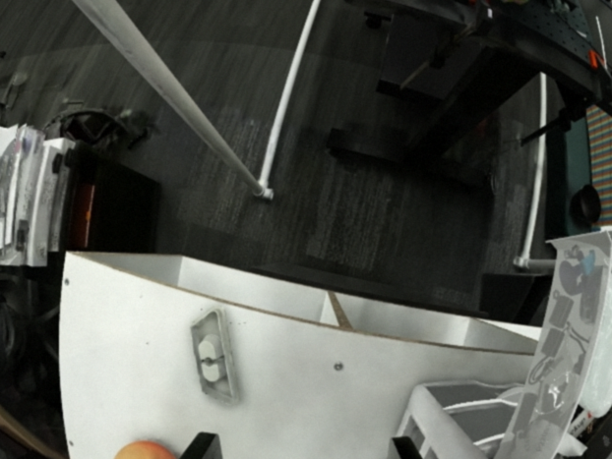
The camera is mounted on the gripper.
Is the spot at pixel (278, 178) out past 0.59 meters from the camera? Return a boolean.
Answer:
true
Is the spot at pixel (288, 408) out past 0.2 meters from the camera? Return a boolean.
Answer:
true
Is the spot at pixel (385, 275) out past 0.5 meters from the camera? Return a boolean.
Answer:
true
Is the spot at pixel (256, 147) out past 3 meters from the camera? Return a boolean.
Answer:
false
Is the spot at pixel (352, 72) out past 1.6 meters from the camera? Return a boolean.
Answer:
false
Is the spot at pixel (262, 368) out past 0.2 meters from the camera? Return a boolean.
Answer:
true
